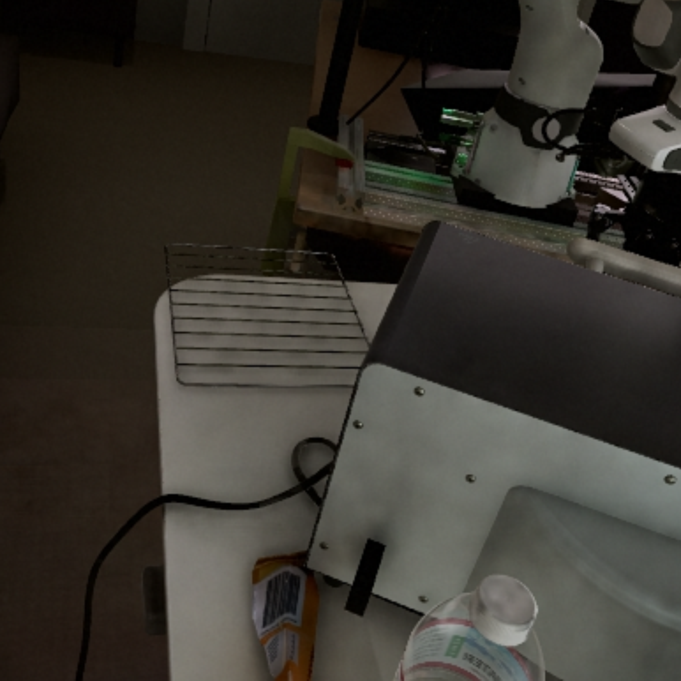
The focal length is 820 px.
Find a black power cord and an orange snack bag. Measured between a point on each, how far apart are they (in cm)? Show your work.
Black power cord: pixel (295, 464), depth ≈ 64.9 cm
Orange snack bag: pixel (286, 614), depth ≈ 52.5 cm
Gap in the image plane ≈ 6.5 cm
Depth gap = 64.9 - 52.5 = 12.4 cm
Total distance = √(gap in the image plane² + depth gap²) = √(6.5² + 12.4²) = 14.0 cm
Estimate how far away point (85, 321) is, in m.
1.968
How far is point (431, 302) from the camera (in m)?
0.525
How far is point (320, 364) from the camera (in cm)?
78.3
